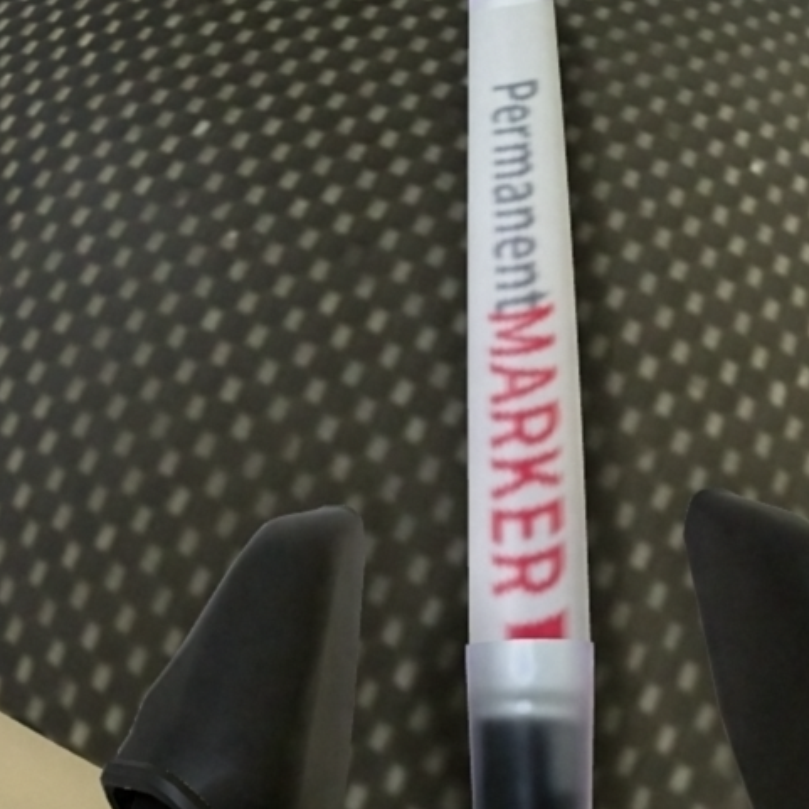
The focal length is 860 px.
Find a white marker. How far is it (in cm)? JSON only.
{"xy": [549, 542], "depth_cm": 10.5}
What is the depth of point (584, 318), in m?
0.129
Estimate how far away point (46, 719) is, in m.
0.110
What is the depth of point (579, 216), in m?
0.133
